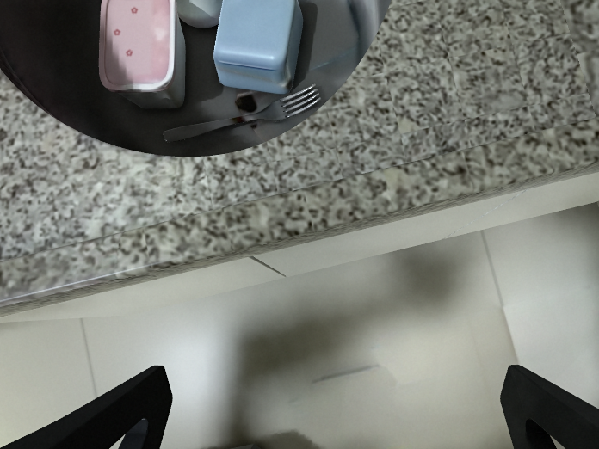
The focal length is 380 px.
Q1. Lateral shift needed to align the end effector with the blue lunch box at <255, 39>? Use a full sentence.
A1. The lateral move that lines the hand up with the blue lunch box at <255, 39> is 80 mm left.

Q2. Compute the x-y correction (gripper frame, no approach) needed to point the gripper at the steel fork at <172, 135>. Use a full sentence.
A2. In the end effector's frame, pointing the fingers straight at the steel fork at <172, 135> calls for a shift of 165 mm left and 20 mm up.

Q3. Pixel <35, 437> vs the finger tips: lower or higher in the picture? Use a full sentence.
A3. In the picture, pixel <35, 437> appears lower than the finger tips.

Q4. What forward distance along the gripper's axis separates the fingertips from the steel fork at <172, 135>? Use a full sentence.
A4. Measured along the approach axis, the fingertips are short of the steel fork at <172, 135> by 324 mm.

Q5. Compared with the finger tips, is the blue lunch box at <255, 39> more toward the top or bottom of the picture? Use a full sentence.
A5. The blue lunch box at <255, 39> is closer to the top edge than the finger tips.

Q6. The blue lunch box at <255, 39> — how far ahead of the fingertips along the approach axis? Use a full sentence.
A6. The axial distance from the jaws to the blue lunch box at <255, 39> is 366 mm.

